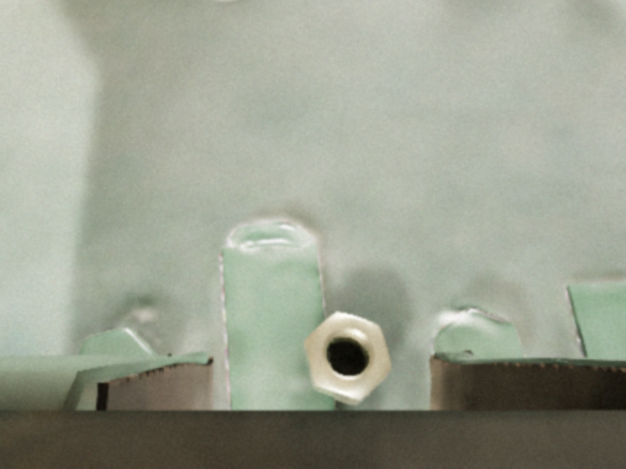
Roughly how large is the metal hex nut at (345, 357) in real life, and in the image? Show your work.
Physical size ~ 1.7 cm
Endpoints: (313, 388), (379, 327)
Apparent size = sqrt((379 - 313)**2 + (388 - 327)**2) = 90 px
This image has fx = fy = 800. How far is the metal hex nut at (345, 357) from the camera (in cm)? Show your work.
Depth = focal length * physical size / apparent size = 800 * 1.7 / 90 = 15.1 cm
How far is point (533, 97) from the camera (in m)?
0.189
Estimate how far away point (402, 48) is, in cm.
19.5
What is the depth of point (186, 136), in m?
0.184
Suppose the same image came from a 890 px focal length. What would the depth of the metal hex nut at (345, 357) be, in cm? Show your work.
Depth = focal length * physical size / apparent size = 890 * 1.7 / 90 = 16.8 cm
